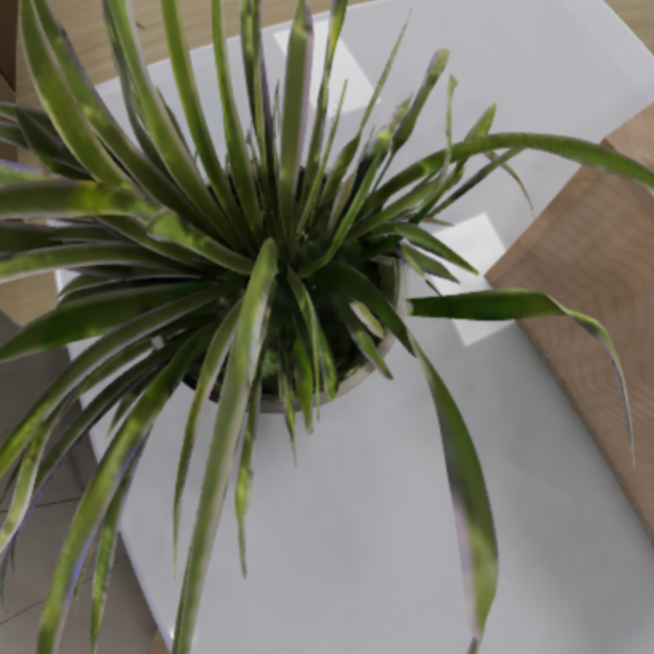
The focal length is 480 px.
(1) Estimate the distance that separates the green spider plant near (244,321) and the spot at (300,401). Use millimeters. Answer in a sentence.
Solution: Measured point to point, the green spider plant near (244,321) and the spot at (300,401) are 114 mm apart.
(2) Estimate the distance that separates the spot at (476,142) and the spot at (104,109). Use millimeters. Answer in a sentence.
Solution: Measured point to point, the spot at (476,142) and the spot at (104,109) are 139 mm apart.
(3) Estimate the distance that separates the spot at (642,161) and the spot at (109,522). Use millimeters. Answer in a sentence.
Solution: Measured point to point, the spot at (642,161) and the spot at (109,522) are 307 mm apart.
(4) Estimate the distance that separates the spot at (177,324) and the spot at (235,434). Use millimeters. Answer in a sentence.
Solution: Measured point to point, the spot at (177,324) and the spot at (235,434) are 170 mm apart.
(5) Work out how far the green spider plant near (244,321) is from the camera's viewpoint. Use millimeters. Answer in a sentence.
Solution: In this image, the depth of the green spider plant near (244,321) is roughly 108 mm.
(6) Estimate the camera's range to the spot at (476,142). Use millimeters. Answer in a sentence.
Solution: The distance from the camera to the spot at (476,142) is 162 mm.
